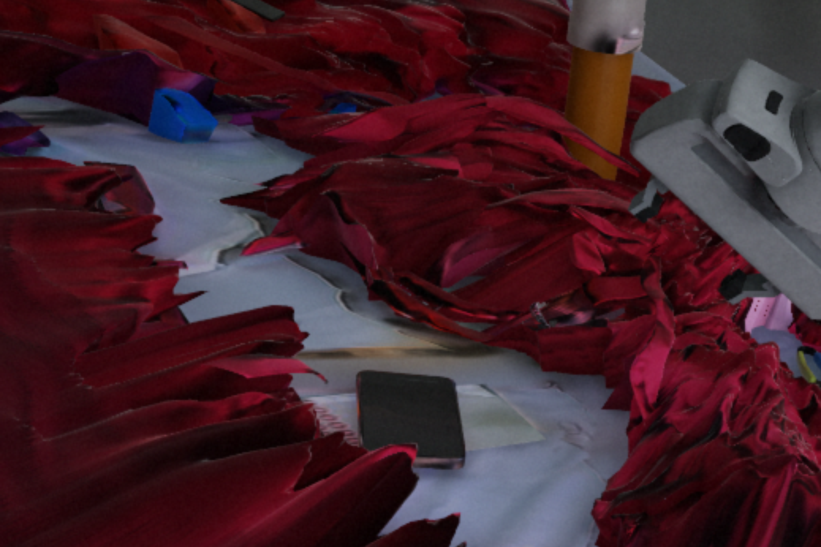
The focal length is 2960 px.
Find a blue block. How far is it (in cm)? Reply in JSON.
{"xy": [184, 125], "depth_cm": 283.7}
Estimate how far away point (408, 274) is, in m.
2.548
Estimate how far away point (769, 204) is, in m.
2.038
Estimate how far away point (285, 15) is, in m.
3.159
